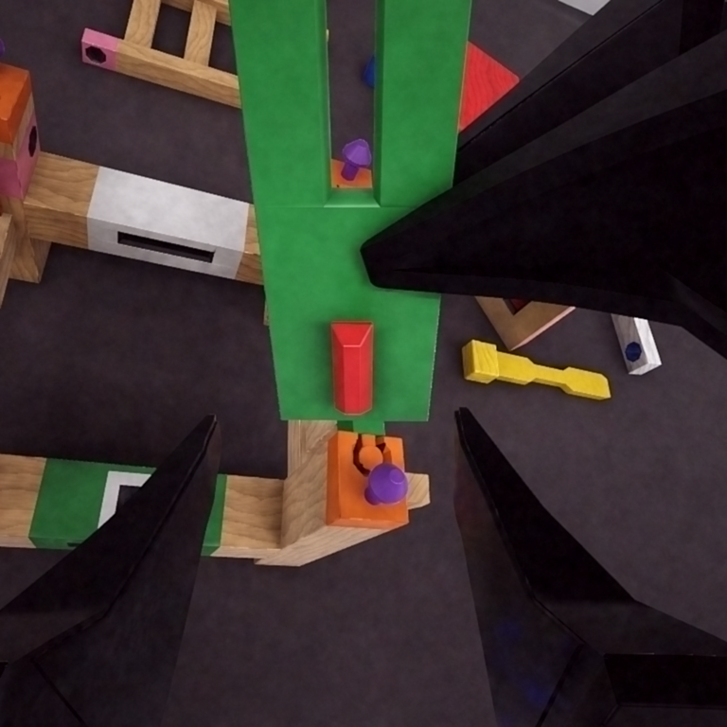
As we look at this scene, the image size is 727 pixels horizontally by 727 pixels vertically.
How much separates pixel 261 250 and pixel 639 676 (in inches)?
3.91

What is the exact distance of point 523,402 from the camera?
0.399 m

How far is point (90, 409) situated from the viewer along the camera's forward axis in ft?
0.960

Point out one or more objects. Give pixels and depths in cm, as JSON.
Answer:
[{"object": "bar", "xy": [631, 328], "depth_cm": 44.8}]

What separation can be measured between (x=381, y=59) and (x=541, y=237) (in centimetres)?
4.4

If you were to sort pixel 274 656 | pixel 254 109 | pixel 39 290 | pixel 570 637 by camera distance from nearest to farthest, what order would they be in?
1. pixel 570 637
2. pixel 254 109
3. pixel 274 656
4. pixel 39 290

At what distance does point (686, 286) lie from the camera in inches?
4.56

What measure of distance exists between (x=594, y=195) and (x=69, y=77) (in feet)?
1.244

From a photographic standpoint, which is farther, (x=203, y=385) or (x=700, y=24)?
(x=203, y=385)

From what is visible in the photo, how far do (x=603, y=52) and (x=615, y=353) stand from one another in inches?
14.85

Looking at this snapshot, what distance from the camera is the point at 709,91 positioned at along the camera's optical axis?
0.082 metres

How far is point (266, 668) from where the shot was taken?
27.5 cm

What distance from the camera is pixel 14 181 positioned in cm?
23.9

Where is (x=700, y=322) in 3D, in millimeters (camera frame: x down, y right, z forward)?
(-7, 61, 105)

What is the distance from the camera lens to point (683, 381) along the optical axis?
47.0 centimetres

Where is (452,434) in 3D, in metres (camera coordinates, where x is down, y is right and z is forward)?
(0.044, 0.056, 0.367)

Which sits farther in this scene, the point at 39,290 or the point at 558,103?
the point at 39,290

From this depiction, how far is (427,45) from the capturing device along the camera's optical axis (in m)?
0.099
